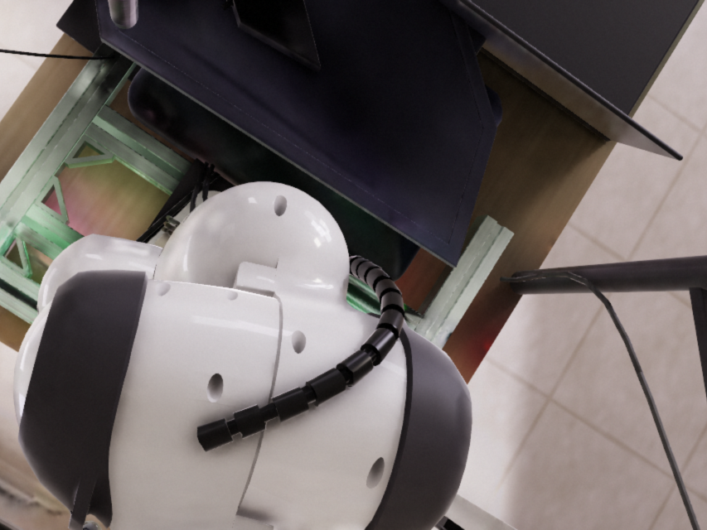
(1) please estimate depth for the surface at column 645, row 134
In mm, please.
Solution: Approximately 1066 millimeters
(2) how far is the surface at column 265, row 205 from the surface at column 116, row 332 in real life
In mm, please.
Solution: Approximately 131 millimeters
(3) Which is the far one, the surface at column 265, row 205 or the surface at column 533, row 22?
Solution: The surface at column 533, row 22
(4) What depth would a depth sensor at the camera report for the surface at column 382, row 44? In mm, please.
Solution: Approximately 1132 millimeters
